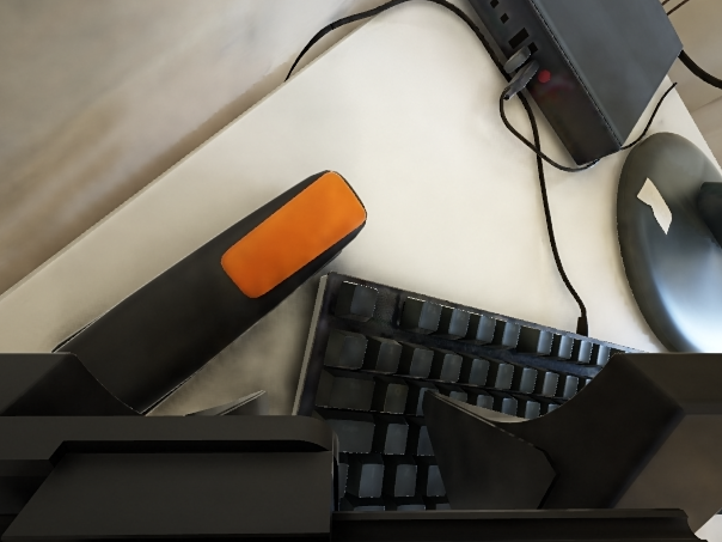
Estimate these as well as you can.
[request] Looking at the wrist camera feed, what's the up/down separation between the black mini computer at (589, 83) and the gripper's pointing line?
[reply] 13.5cm up.
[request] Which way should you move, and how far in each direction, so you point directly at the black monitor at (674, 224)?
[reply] 32.0cm to the right, 1.6cm up.
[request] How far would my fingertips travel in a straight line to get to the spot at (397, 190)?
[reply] Approx. 12.8cm.
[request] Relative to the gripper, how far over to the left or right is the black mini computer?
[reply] 18.6cm to the right.
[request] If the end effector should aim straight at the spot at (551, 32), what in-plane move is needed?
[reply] 15.0cm to the right, 16.6cm up.
